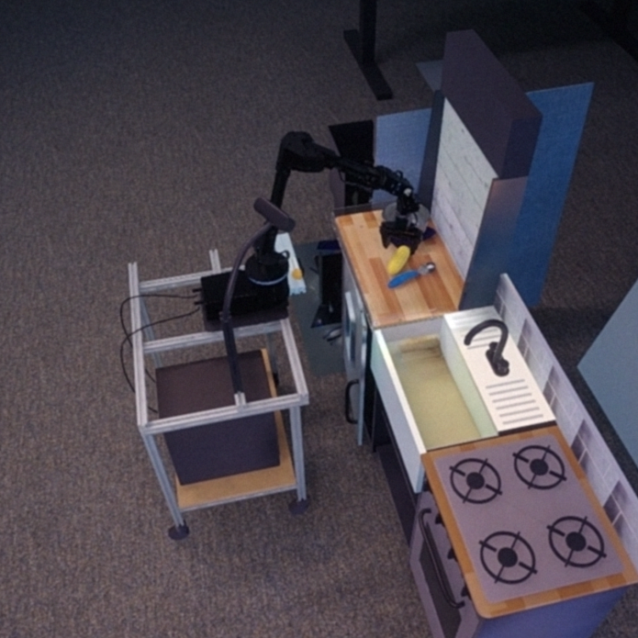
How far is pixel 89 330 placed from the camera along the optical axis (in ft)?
7.38

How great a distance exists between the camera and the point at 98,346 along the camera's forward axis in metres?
2.20

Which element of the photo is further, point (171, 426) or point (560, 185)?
point (560, 185)

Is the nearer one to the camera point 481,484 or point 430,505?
point 481,484

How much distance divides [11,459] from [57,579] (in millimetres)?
403

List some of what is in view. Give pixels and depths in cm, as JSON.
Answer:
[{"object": "oven", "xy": [435, 577], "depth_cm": 144.5}]

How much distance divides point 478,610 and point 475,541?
115 mm

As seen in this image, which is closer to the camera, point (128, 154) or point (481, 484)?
point (481, 484)

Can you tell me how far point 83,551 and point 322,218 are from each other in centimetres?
142.8

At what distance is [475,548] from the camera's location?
117.4cm

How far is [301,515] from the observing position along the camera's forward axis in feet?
5.89

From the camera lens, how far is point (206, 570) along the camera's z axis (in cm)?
169.9

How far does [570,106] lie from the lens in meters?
1.77

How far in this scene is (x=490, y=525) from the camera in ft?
3.94

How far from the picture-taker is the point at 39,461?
6.304 ft

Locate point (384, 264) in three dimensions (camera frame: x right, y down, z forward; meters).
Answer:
(0.156, -0.129, 1.665)

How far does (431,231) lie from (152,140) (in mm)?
1697

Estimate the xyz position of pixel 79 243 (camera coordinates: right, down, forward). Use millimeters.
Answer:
(-873, -274, 2544)
